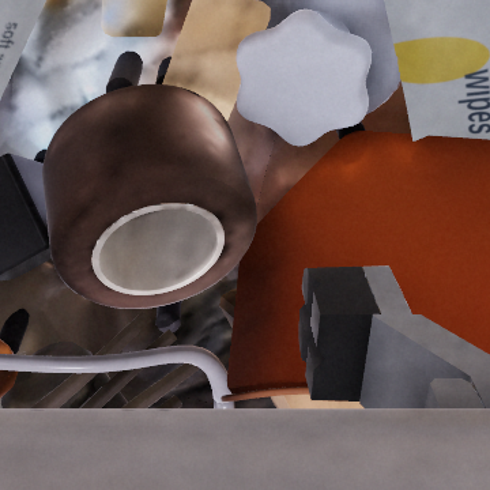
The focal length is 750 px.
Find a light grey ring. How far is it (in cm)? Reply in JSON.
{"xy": [203, 362], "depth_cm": 19.5}
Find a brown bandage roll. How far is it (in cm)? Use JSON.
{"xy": [164, 178], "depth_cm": 15.2}
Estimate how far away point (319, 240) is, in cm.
18.3
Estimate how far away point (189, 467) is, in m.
0.077
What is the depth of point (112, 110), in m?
0.161
